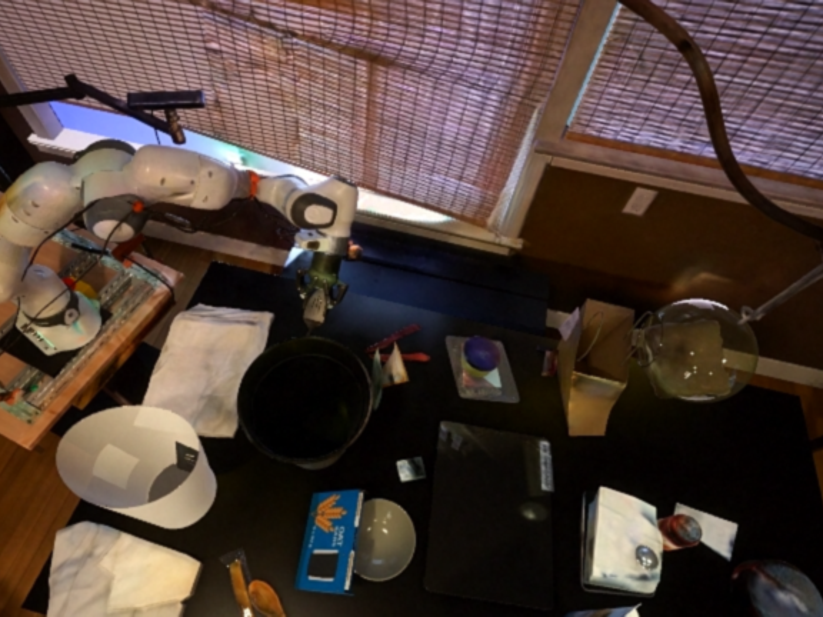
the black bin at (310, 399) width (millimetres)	278
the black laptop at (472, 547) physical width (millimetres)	285
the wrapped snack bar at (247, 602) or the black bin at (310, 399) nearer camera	wrapped snack bar
